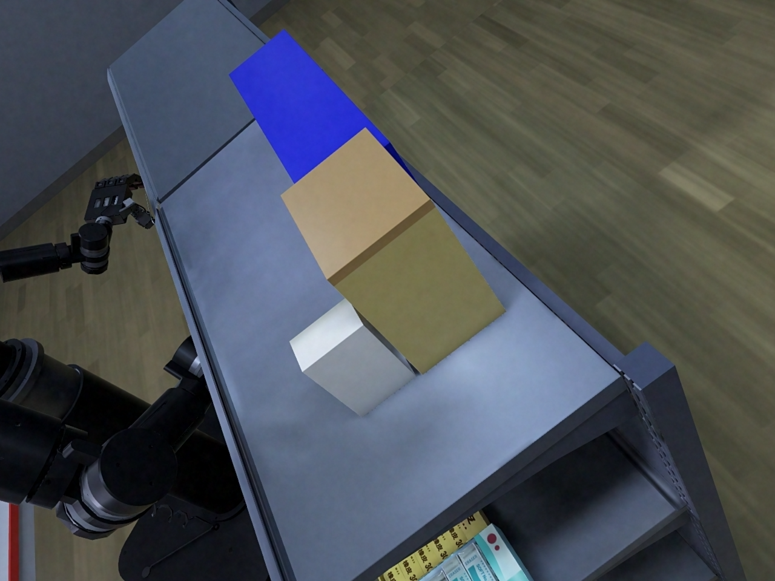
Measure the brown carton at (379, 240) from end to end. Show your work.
Actual span ~ 19.1 cm
Edges: (318, 164), (462, 344)
Span in the image = sqrt((462 - 318)**2 + (344 - 164)**2) = 231 px
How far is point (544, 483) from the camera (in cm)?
75.5
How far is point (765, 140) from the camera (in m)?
1.927
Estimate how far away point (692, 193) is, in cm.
194.9
